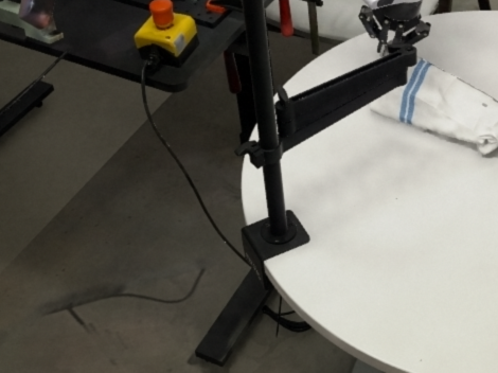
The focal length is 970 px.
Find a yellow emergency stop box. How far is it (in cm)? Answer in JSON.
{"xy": [178, 37], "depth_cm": 160.6}
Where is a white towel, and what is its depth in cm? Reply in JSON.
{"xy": [438, 110], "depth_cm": 167.6}
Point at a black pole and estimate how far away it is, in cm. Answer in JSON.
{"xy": [255, 3], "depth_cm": 123.8}
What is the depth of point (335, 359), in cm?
216.2
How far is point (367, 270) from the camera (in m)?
1.460
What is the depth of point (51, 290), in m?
2.321
